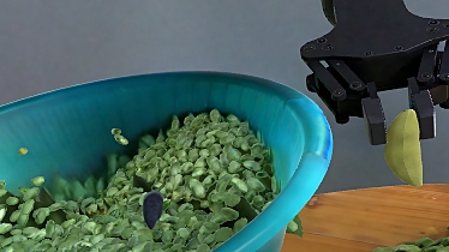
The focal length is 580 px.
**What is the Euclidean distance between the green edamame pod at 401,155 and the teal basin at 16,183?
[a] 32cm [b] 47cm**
[b] 47cm

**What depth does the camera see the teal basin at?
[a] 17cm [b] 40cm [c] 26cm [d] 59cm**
[d] 59cm

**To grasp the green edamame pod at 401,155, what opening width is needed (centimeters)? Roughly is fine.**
2cm

